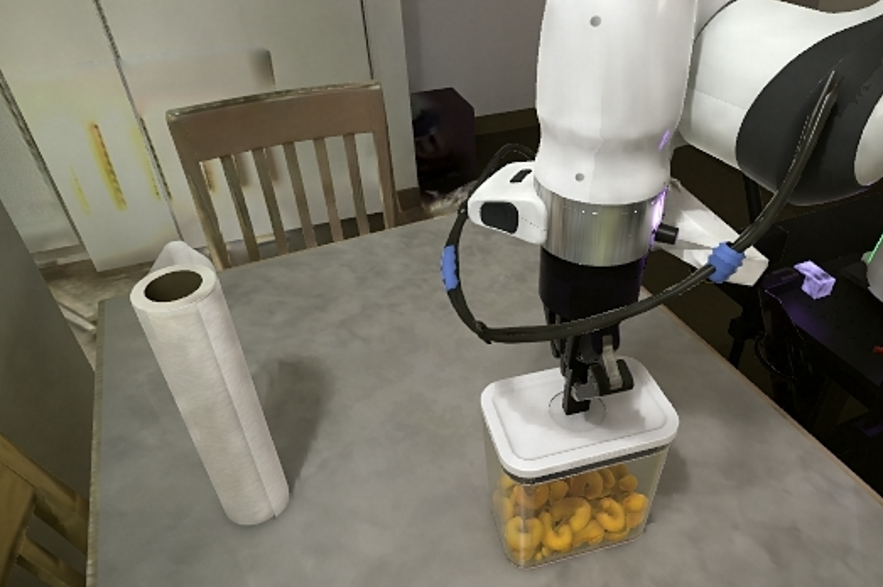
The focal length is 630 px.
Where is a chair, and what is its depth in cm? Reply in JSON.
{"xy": [350, 105], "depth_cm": 131.9}
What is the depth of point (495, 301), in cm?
94.1
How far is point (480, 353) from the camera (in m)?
0.849
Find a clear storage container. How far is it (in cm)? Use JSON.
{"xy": [618, 516], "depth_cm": 58.7}
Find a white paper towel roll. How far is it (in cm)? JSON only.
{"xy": [206, 392], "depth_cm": 53.3}
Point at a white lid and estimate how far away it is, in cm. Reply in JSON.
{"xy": [647, 419], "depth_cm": 54.3}
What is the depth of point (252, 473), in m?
0.606
